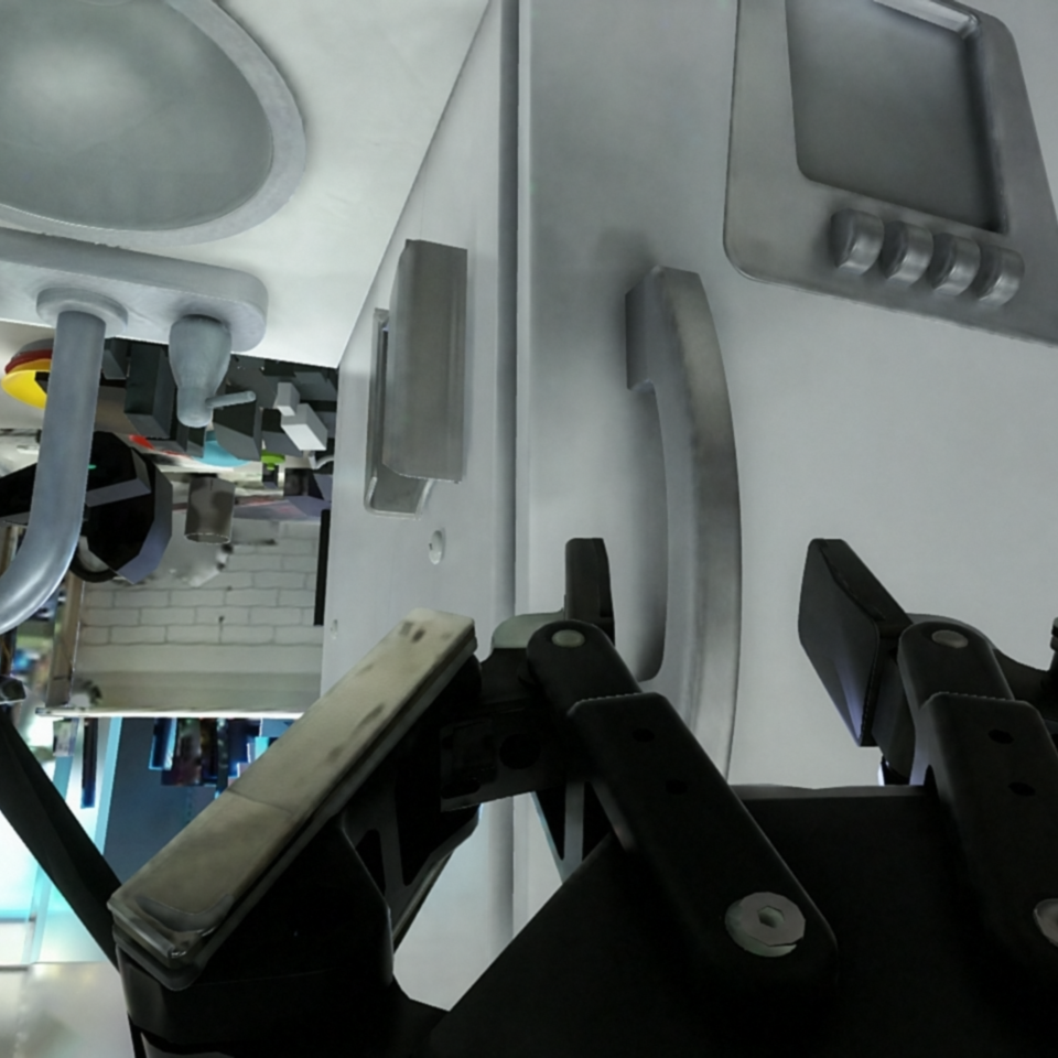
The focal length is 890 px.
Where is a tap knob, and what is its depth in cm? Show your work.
Pixel: (189, 356)
Edge pixels: (181, 317), (216, 406)
Size in pixels = √((216 − 181)² + (406 − 317)²) = 96 px
Real size ≈ 4.4 cm
Depth = focal length × real size / size in pixels = 890 × 4.4 / 96 = 40.8 cm
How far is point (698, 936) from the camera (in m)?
0.071
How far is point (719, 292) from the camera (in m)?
0.237
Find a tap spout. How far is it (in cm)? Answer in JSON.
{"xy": [69, 379], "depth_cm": 38.2}
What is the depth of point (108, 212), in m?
0.363
